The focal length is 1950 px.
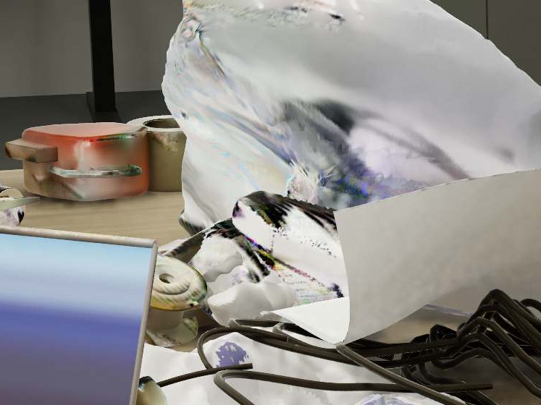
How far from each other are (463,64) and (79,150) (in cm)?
44.9

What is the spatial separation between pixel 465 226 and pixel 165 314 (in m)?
0.255

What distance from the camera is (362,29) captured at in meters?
1.309

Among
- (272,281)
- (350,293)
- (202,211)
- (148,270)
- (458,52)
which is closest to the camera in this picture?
(148,270)

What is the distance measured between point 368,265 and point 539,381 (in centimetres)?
16.7

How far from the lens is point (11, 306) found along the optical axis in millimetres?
876

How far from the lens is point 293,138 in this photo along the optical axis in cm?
131.9

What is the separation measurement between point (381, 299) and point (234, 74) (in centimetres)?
30.8

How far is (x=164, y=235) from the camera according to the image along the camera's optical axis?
1.528m

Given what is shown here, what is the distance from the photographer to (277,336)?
1106mm

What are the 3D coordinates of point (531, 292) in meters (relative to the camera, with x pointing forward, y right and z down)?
(1.195, 0.160, 0.055)

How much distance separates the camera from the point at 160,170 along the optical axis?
5.478ft

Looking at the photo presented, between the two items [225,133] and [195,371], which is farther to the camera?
[225,133]

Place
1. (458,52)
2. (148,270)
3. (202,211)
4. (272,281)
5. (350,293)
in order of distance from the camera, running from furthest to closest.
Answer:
(202,211) > (458,52) > (272,281) > (350,293) > (148,270)

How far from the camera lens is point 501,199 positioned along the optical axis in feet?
3.499

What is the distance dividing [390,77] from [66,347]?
50.2 centimetres

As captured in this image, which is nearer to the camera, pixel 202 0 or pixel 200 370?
pixel 200 370

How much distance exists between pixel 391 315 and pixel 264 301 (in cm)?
14.4

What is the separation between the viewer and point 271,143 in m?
1.329

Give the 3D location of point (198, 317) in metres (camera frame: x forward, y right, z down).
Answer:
(1.277, -0.047, 0.076)

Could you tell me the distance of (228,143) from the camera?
1.357 meters

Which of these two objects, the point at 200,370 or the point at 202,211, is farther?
the point at 202,211

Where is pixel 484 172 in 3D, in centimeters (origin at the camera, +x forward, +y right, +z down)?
(127.3, 14.0, -2.0)
